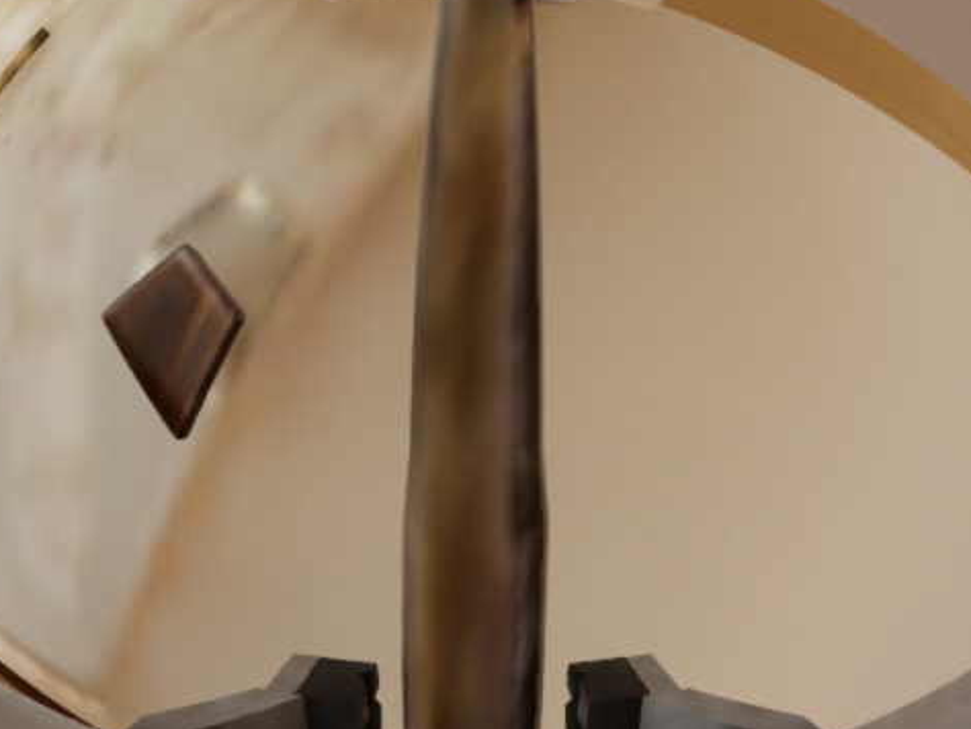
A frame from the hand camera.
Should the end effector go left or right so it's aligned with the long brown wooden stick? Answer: left
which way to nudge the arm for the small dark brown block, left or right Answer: left
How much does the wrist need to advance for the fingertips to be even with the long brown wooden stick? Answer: approx. 3.7 centimeters
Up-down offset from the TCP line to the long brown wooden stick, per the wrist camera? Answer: 20.3 centimeters up
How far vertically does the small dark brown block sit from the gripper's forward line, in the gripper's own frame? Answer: 7.8 centimeters up
